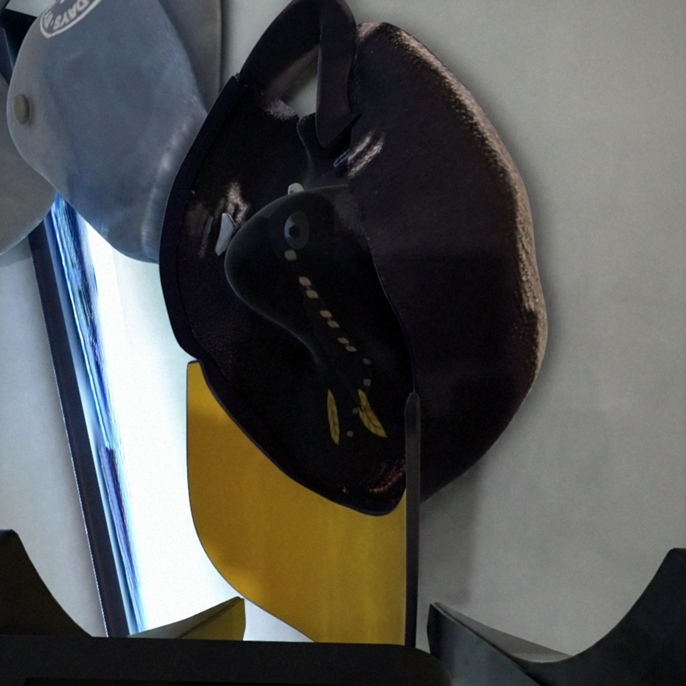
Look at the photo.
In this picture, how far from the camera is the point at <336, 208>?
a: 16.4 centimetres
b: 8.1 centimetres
a
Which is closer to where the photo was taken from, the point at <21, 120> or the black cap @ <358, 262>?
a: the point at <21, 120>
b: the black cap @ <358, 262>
b
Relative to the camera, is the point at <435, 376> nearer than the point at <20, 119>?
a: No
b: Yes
b
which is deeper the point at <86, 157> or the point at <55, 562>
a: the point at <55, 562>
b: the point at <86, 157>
a
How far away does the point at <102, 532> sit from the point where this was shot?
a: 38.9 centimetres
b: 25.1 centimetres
a
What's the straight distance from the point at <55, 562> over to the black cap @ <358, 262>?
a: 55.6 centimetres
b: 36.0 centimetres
b
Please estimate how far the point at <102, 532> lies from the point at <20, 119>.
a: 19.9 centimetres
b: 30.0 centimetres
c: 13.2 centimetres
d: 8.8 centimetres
b
